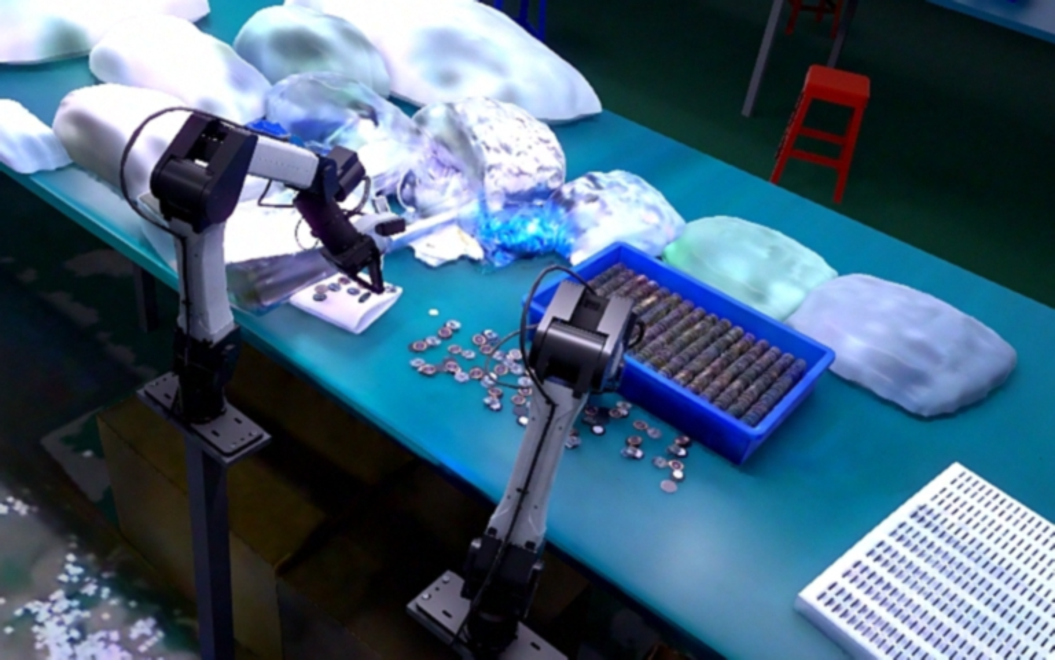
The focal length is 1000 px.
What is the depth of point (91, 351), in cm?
278.0
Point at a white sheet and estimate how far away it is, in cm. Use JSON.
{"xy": [337, 308], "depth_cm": 174.1}
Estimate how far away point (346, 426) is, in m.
2.138
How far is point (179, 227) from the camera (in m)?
1.288
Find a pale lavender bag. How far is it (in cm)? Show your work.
Pixel: (921, 340)
Edges: (806, 295), (990, 390)
Apparent size = sqrt((990 - 806)**2 + (390 - 295)**2) = 207 px
Actual size ~ 36.4 cm
Depth = focal length * actual size / apparent size = 1000 * 36.4 / 207 = 175.8 cm
